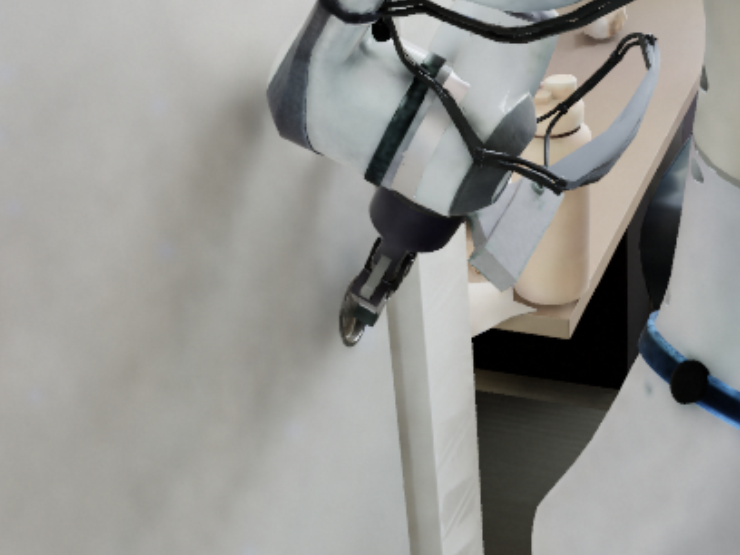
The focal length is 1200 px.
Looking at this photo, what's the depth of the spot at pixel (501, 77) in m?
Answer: around 0.83 metres
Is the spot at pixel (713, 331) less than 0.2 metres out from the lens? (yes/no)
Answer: no
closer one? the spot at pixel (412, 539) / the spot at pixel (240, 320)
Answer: the spot at pixel (240, 320)
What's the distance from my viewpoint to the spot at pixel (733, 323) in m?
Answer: around 0.49 metres
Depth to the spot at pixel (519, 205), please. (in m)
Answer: around 0.98 metres
